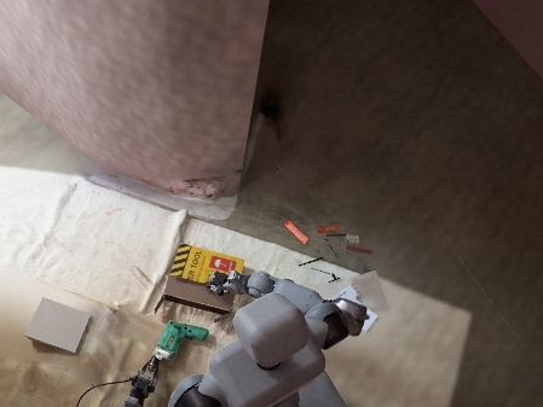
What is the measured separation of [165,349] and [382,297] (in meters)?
0.96

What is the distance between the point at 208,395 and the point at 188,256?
972 mm

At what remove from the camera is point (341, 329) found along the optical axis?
63.56 inches

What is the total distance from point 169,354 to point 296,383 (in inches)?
33.18

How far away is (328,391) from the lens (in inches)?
80.16

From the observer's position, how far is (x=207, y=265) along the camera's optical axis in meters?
2.39

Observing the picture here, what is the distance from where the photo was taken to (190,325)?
7.535ft

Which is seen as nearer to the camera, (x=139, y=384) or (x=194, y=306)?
(x=139, y=384)

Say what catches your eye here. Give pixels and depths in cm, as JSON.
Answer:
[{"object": "green electric drill", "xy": [169, 350], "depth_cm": 222.9}, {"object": "greyish beige sheet", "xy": [368, 291], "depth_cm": 250.1}]

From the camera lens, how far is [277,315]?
1302 mm

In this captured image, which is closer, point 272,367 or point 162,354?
point 272,367

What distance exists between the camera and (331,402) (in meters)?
2.02

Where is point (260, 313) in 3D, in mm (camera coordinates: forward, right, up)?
(1326, -25, -258)

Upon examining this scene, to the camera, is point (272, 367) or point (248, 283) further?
point (248, 283)

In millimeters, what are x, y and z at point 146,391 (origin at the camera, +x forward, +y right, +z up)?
(2090, -465, -705)

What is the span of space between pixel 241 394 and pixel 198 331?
2.751 ft

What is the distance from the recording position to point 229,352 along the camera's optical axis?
5.004 ft

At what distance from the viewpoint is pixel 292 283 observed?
2.06m
